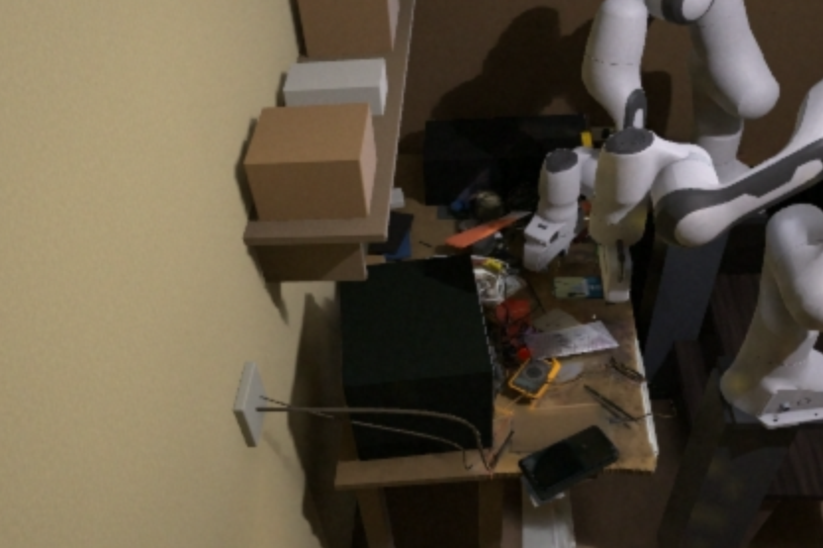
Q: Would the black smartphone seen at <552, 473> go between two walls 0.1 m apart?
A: yep
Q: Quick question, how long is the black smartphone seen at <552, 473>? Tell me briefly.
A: Approximately 0.18 m.
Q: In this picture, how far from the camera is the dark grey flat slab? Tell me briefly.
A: Looks like 1.44 m.
